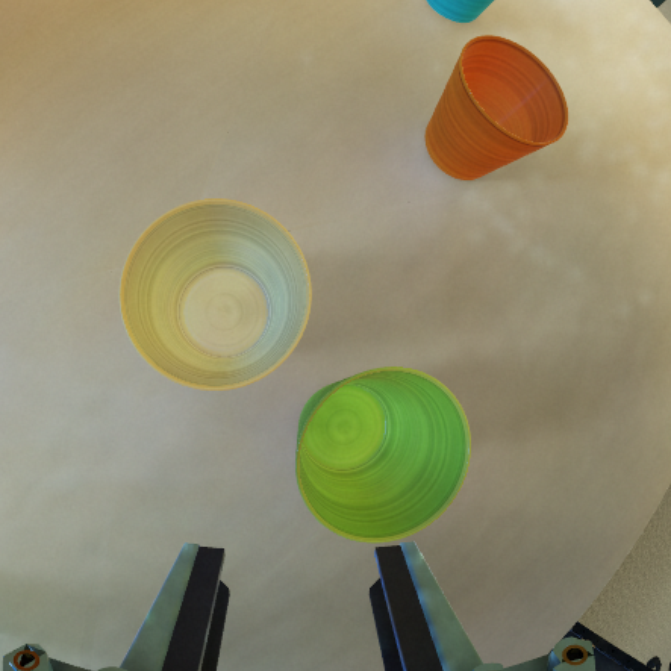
the green plastic cup at (402, 479) ahead of fingertips along the tool axis:
9 centimetres
end effector tip to the orange-red plastic cup at (488, 109) distance:
30 centimetres
TCP centering move for the yellow plastic cup at (215, 314):
left: 5 centimetres, up: 6 centimetres
end-effector offset to pixel (55, 65):
left: 19 centimetres, up: 24 centimetres, forward: 17 centimetres
the green plastic cup at (402, 479) horizontal side vs hand:
right
pixel (449, 347) left/right of gripper:
right
sensor-to-yellow plastic cup at (215, 314) distance:
24 centimetres
claw tip to pixel (294, 418) distance:
13 centimetres
